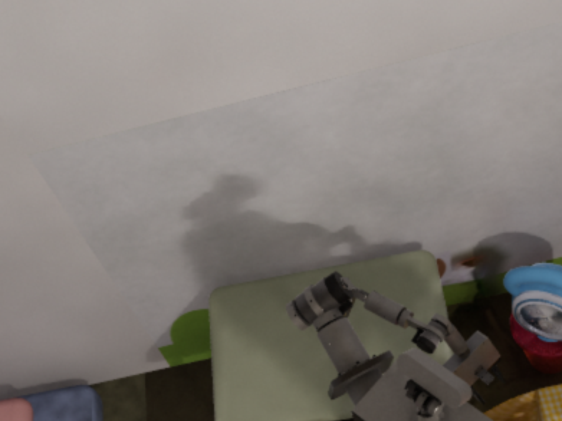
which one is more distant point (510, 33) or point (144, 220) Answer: Point (144, 220).
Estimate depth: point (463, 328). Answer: 3.59 metres.
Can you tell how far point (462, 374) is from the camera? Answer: 2.63 metres.
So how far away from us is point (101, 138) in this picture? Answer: 2.66 metres.
